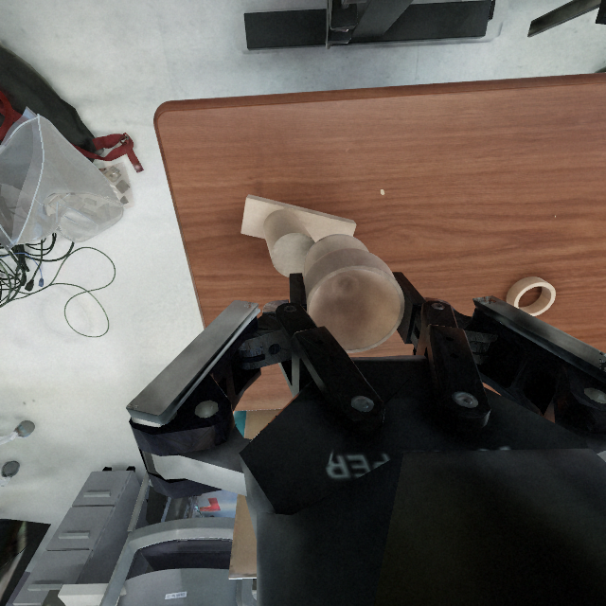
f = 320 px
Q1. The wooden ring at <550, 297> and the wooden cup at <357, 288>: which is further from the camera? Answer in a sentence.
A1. When the wooden ring at <550, 297> and the wooden cup at <357, 288> are compared by camera distance, the farther is the wooden ring.

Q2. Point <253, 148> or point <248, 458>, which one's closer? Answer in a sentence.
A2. Of point <248, 458> and point <253, 148>, the one in front from the camera's view is point <248, 458>.

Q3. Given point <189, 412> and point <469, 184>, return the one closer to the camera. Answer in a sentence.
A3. Of the two, point <189, 412> and point <469, 184>, the one nearest the camera is point <189, 412>.

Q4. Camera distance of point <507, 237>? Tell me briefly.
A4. In camera coordinates, point <507, 237> has a depth of 30.8 centimeters.

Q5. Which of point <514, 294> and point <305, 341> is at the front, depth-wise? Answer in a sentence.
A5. In this photo, of point <514, 294> and point <305, 341>, the one closer to the camera is point <305, 341>.

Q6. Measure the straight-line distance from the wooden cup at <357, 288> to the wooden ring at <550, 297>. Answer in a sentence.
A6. The Euclidean distance from the wooden cup at <357, 288> to the wooden ring at <550, 297> measures 27.2 centimeters.

